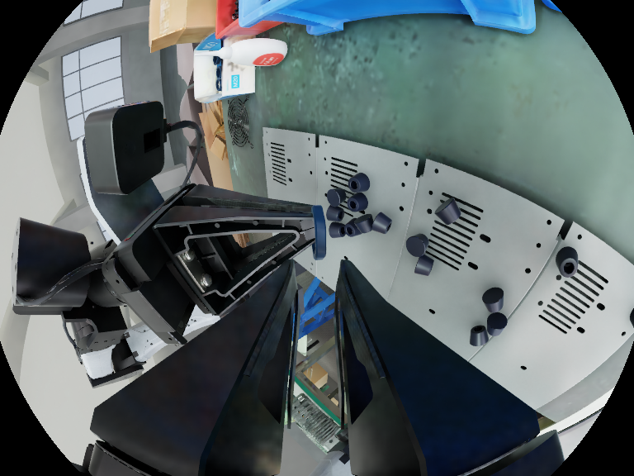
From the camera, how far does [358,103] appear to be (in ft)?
0.590

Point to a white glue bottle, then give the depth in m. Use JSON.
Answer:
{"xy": [263, 47], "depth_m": 0.183}

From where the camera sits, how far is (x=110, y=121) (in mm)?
58

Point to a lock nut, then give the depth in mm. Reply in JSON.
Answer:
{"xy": [317, 253], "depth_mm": 104}

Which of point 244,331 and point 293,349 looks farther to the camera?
point 293,349

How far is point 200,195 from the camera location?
0.391ft

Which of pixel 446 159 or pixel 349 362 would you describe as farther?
pixel 446 159

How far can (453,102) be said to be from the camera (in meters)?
0.121

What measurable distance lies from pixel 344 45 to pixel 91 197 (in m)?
0.225

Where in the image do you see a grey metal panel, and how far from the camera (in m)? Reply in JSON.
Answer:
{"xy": [518, 226], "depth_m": 0.112}

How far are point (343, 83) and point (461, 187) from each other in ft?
0.462

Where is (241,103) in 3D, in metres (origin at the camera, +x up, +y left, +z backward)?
(0.226, 0.127, -0.327)

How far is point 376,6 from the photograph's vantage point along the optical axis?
9.9 cm

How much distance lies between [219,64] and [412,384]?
50.5 centimetres

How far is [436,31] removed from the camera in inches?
3.91

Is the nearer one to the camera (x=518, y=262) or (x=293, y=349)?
(x=293, y=349)

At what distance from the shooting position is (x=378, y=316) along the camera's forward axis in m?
0.049

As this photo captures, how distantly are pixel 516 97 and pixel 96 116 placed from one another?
224 mm

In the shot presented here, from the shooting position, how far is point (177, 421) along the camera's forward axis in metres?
0.019

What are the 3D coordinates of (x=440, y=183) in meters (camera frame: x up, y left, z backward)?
(0.040, -0.090, -0.148)
